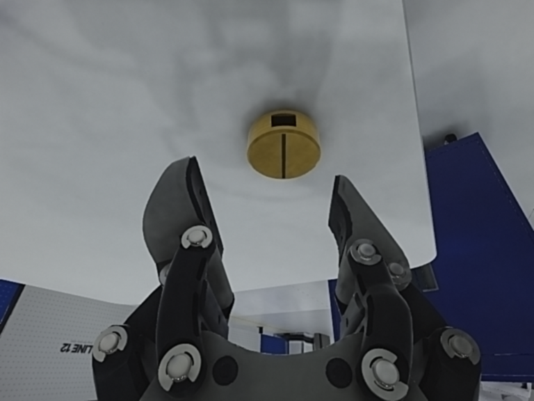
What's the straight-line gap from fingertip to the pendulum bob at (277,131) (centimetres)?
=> approx. 2.4 cm
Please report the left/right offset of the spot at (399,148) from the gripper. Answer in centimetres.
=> 7.4 cm to the right
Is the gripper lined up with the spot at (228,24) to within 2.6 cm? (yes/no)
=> no
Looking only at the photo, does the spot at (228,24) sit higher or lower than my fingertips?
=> higher
